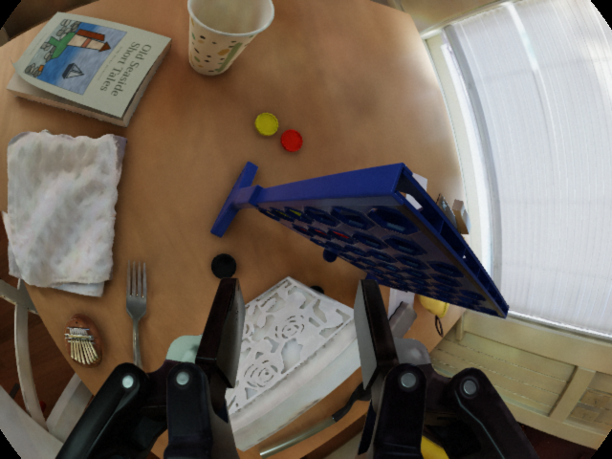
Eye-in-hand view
the surface at <272, 88> vs the white cloth at <37, 219> depth delta (millimeters)	156
the surface at <362, 118> vs the black token at <220, 267> depth delta (millimeters)	102
the surface at <113, 213> vs the surface at <152, 395> depth delta (millimeters)	160
the surface at <312, 162>–the black token at <220, 267> distance (millimeters)	191
the silver fork at <136, 312>-the surface at <312, 162> closer to camera	silver fork at <136, 312>
the white rectangular block at <306, 339> depth from viewpoint (millimeters)	214
